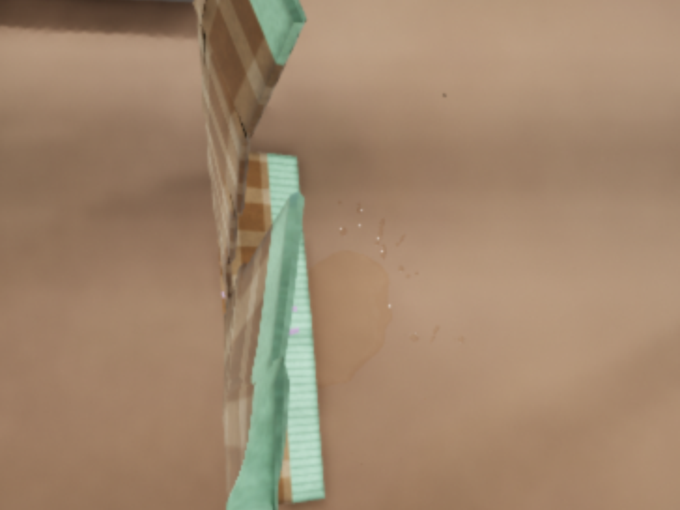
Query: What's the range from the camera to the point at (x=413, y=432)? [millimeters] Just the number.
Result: 642
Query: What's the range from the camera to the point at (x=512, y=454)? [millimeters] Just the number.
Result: 654
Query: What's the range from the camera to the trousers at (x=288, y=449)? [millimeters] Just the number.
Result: 603
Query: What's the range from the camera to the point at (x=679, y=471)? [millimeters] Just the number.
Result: 678
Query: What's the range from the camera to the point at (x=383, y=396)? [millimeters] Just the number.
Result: 644
